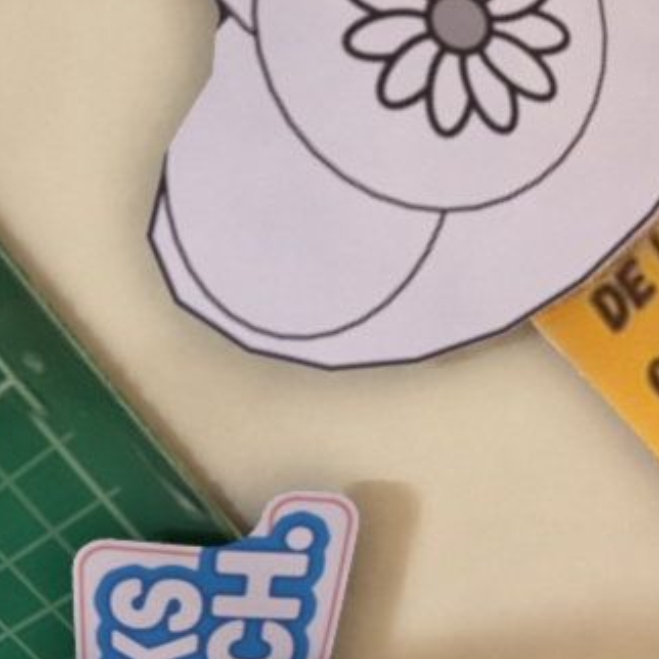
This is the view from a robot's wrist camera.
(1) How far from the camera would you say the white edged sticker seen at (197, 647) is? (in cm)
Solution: Around 8.7 cm
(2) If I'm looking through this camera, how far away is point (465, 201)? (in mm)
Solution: Around 80 mm
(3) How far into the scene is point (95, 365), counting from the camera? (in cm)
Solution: Around 8.2 cm
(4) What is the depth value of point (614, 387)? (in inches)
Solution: Around 3.6 in
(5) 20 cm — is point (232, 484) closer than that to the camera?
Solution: Yes
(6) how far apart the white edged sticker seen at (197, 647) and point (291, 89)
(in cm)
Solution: Around 7.6 cm
